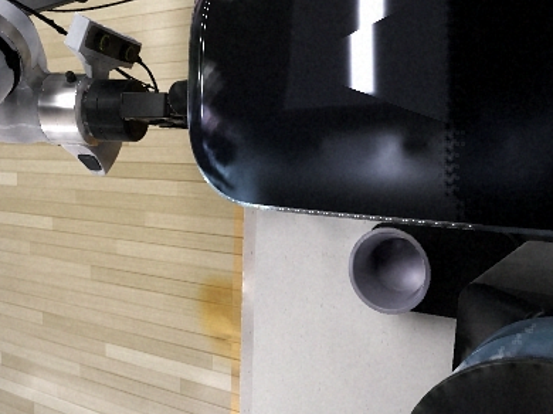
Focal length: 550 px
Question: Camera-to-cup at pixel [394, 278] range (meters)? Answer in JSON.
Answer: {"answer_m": 0.571}

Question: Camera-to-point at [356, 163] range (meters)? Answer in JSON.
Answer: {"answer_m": 0.285}

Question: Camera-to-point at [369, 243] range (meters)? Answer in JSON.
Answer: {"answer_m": 0.555}

